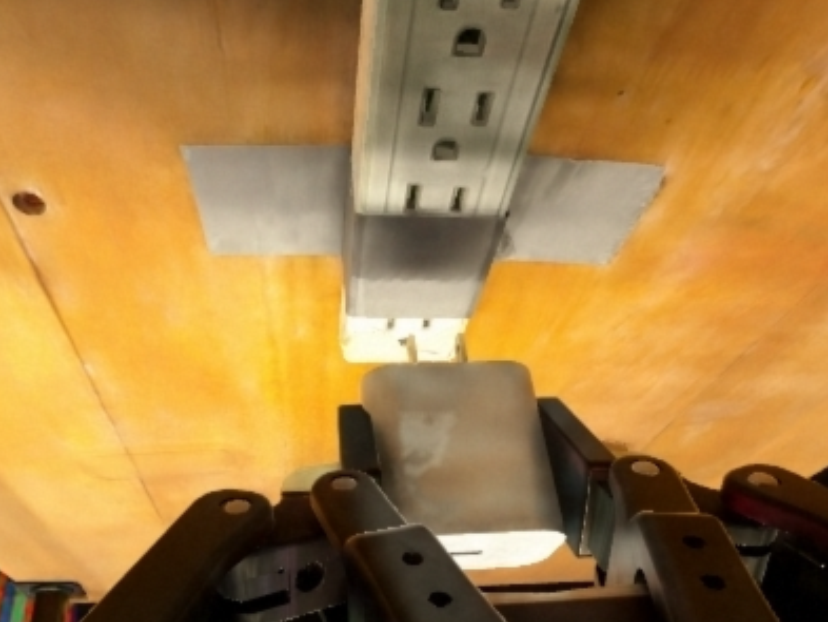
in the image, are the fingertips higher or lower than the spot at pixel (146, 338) lower
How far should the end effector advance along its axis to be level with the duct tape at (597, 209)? 3.1 inches
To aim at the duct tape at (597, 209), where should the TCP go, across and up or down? 2.6 inches to the right; 1.8 inches up
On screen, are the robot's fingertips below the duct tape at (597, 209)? yes
